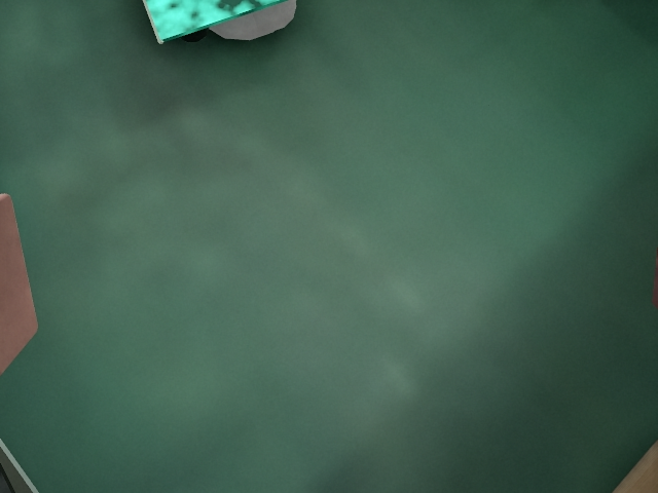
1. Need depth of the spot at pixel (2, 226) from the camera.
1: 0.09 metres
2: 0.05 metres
1
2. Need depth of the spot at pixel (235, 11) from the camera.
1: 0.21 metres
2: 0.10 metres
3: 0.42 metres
1
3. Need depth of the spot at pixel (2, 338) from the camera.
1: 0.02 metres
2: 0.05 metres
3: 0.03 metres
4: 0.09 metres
4
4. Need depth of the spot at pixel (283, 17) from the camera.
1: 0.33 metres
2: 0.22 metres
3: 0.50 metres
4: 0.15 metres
2
